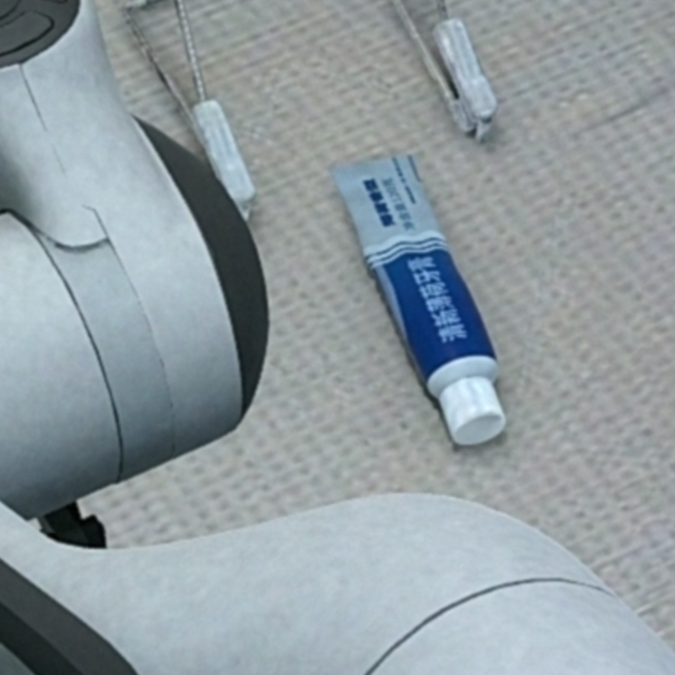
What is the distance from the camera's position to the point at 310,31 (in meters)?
2.011

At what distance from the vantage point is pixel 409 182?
76.52 inches

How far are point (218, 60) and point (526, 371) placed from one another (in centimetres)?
26.4

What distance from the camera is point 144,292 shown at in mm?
1137

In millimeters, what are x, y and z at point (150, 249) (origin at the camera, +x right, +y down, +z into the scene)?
(-59, -28, 1142)

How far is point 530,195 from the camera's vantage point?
6.395ft

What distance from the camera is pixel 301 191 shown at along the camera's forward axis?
194.3 centimetres

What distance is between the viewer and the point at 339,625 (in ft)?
3.152

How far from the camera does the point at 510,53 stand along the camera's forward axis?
2009mm

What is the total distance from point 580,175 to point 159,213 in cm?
83.3

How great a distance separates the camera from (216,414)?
45.72 inches

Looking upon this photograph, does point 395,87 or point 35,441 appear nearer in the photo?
point 35,441

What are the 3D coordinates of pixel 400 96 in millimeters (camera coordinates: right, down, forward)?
(35, -133, 1986)

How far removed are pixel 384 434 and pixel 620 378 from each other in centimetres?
12.9

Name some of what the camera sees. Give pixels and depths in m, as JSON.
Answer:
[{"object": "silver metal folding stand", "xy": [470, 76], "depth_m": 1.948}]

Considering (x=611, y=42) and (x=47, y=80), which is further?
(x=611, y=42)

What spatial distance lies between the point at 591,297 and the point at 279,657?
0.960 m

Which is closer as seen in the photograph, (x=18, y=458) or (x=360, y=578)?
(x=360, y=578)
